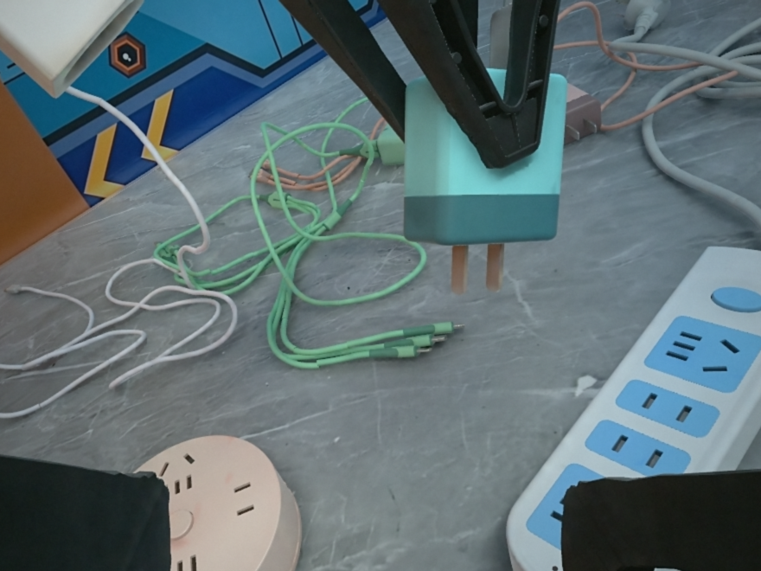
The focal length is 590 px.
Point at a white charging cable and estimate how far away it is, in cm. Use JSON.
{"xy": [160, 162], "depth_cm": 31.8}
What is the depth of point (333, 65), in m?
0.76
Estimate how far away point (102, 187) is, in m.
0.72
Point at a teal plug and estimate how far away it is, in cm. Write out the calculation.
Pixel: (432, 184)
Endpoints: (403, 182), (560, 185)
Size in the image = √((560 - 403)² + (185 - 182)²) = 157 px
Physical size ≈ 4.3 cm
Depth = focal length · physical size / size in the image = 590 · 4.3 / 157 = 16.2 cm
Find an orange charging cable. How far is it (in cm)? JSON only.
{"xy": [601, 44], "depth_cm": 45.6}
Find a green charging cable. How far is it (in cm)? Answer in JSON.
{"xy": [224, 284], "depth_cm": 45.2}
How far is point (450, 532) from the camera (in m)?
0.26
